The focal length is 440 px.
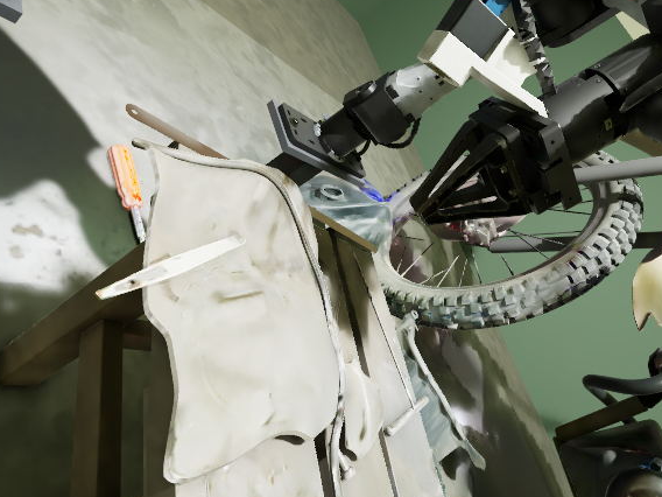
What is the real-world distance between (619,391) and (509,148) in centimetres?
67.3

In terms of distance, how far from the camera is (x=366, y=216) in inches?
39.68

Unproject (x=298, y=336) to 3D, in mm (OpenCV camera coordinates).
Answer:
(-20, 58, 295)

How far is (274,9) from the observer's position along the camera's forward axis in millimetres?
1637

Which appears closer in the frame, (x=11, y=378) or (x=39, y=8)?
(x=11, y=378)

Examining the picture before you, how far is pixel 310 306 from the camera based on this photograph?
325mm

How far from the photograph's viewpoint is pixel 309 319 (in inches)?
12.39

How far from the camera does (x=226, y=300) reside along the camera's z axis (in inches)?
10.86

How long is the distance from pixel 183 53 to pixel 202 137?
9.41 inches

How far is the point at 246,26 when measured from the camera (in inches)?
53.73

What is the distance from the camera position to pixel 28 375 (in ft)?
1.529

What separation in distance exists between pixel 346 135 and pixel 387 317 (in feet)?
1.041

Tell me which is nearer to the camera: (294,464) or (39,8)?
(294,464)

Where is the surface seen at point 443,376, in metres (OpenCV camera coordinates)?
(0.340, 0.384, 1.303)

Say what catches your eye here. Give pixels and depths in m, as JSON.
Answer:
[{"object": "motorcycle wheel", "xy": [499, 308], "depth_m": 0.822}, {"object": "orange screwdriver", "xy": [125, 181], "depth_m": 0.688}, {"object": "long brown hacksaw blade", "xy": [195, 145], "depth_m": 0.339}]

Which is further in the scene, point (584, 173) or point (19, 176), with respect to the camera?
point (584, 173)

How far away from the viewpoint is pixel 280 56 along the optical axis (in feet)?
4.814

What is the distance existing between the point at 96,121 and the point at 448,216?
63.1 cm
